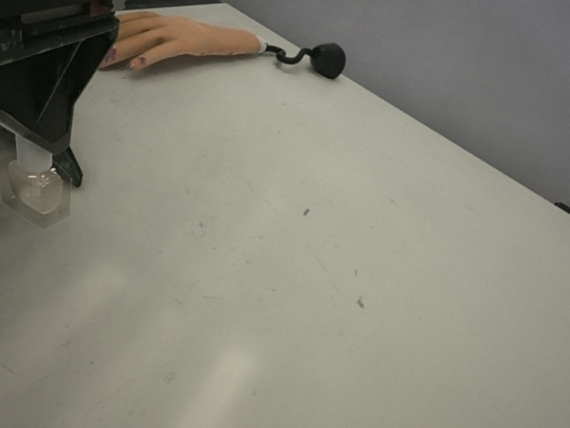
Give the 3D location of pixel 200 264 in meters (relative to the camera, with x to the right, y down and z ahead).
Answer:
(-0.056, 0.033, 0.241)

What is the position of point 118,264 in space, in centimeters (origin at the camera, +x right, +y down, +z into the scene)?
(-10.0, 3.1, 21.8)

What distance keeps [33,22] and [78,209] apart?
0.464 feet

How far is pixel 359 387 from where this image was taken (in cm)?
22.5

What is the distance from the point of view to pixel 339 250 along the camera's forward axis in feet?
1.01

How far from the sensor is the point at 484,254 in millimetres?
399

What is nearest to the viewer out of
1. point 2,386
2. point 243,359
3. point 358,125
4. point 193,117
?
point 2,386

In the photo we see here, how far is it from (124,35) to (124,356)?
31.9 centimetres

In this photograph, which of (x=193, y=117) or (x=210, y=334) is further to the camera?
(x=193, y=117)

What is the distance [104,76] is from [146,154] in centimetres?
11.6

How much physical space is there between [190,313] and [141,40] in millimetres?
291

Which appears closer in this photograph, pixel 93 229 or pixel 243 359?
pixel 243 359

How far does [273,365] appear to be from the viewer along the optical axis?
0.21 m

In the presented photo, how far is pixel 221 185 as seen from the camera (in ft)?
1.00

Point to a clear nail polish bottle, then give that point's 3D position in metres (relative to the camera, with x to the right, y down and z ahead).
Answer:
(33, 192), at (-0.136, -0.012, 0.196)

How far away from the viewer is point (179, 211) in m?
0.27

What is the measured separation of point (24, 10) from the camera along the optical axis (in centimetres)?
10.2

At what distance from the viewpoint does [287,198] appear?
1.078ft
